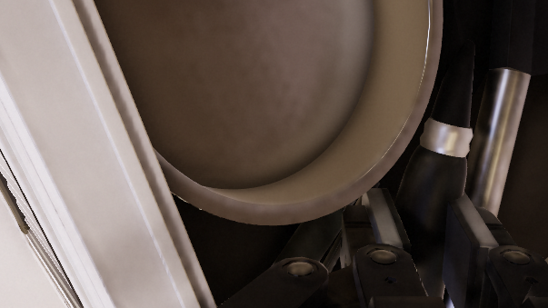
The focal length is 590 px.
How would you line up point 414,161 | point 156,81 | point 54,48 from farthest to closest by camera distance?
point 414,161, point 156,81, point 54,48

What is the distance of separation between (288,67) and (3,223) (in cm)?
31.3

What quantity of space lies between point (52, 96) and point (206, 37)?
0.050m

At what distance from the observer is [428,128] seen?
0.507 feet

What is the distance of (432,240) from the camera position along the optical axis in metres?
0.154

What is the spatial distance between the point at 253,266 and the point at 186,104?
0.180ft

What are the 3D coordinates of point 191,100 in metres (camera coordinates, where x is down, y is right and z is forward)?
(-0.012, -0.019, 0.134)

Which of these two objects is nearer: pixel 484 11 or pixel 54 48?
pixel 54 48

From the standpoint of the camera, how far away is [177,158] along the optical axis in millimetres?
134

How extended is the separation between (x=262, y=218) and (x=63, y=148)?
45 millimetres

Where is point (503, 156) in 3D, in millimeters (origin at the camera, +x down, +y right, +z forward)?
(1, 66, 168)

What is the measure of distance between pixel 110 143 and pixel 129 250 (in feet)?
0.064

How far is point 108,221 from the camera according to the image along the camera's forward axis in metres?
0.101

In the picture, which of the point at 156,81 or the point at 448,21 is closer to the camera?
the point at 156,81

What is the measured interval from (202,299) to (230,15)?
0.065 m

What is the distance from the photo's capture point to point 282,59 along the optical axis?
5.78 inches

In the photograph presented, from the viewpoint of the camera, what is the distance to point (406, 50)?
0.153m

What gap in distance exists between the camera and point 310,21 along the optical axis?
151 millimetres

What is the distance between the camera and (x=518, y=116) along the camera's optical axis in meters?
0.167

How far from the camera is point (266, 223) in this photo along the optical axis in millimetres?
124

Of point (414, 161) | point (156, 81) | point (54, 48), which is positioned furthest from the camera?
point (414, 161)

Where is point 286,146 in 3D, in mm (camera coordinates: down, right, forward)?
(-2, 3, 150)

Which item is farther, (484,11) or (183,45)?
(484,11)
